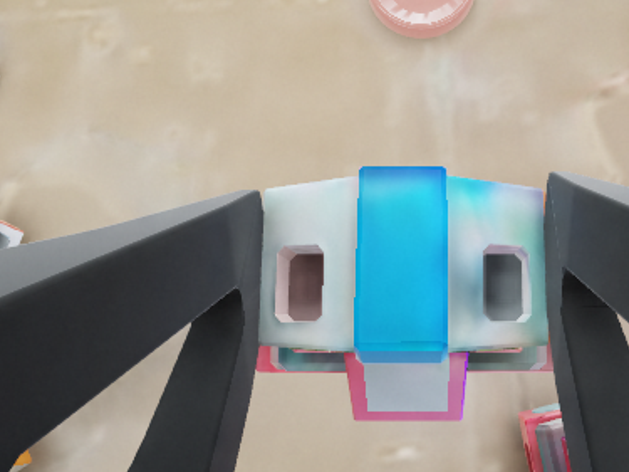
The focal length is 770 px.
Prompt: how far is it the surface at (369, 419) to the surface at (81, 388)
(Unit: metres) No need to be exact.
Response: 0.07 m

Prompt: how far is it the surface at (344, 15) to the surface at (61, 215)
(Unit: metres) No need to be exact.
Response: 0.10 m

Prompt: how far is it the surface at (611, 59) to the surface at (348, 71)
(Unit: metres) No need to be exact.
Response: 0.08 m

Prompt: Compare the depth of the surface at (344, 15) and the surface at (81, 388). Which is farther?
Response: the surface at (344, 15)

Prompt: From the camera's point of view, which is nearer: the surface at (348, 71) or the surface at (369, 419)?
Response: the surface at (369, 419)

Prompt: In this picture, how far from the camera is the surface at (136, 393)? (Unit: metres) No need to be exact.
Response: 0.22 m

